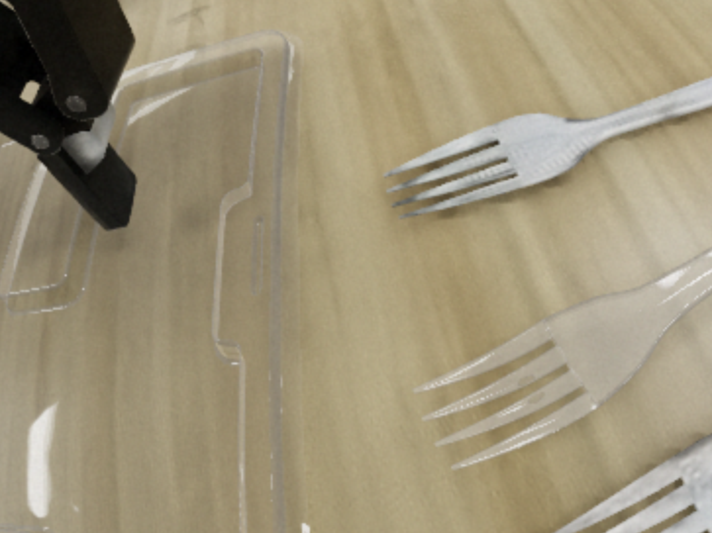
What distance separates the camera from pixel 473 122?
18.2cm

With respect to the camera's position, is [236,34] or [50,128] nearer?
[50,128]

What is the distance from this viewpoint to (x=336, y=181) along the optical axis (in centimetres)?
18.3

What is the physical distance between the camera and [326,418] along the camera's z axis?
14.3 cm

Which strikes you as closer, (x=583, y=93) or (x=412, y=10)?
(x=583, y=93)

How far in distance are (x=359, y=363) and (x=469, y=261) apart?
4.0 cm

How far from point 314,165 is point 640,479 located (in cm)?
13.3

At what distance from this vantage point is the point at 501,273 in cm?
15.2

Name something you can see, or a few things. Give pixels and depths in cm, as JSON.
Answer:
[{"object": "clear plastic fork", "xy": [601, 361], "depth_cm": 12.7}]

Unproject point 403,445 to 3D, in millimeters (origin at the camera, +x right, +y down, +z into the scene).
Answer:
(10, 43, 135)

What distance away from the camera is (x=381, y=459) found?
0.441 feet

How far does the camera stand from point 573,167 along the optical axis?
6.28 inches

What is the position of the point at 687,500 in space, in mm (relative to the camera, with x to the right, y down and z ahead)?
(70, 54, 107)

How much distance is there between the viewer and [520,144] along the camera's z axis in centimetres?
17.0

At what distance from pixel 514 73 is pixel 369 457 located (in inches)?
5.32

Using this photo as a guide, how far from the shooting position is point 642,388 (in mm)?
126

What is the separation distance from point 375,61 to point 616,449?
0.158 meters

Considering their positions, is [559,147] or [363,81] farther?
[363,81]
